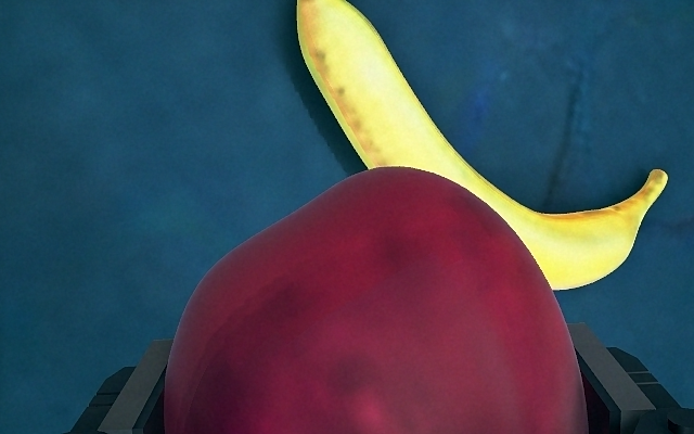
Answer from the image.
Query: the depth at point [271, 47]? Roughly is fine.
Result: Approximately 0.31 m.
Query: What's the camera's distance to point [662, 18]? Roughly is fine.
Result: Approximately 0.37 m.
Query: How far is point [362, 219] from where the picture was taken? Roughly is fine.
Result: Approximately 0.12 m.
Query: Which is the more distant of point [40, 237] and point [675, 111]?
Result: Point [675, 111].
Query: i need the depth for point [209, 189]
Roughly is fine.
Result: Approximately 0.31 m.
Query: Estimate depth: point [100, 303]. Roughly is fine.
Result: Approximately 0.31 m.
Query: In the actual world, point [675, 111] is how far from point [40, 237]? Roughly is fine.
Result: Approximately 0.29 m.
